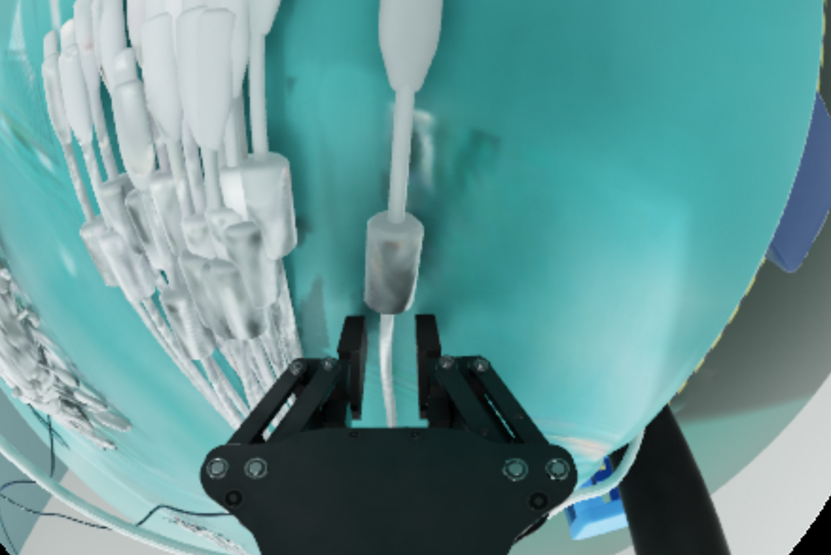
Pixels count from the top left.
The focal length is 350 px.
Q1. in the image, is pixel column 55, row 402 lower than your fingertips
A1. yes

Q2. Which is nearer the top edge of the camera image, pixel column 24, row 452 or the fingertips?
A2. the fingertips

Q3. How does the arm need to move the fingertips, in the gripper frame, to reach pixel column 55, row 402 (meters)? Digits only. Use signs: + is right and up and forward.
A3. [-0.392, -0.181, +0.017]

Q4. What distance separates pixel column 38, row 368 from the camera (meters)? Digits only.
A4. 0.195

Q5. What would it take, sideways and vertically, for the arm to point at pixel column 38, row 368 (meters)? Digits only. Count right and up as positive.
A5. [-0.361, -0.117]

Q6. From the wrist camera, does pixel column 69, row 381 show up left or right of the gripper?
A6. left

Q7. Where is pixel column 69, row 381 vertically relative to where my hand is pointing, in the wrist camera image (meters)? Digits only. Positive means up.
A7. -0.112

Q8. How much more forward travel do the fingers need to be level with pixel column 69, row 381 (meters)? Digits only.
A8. 0.013

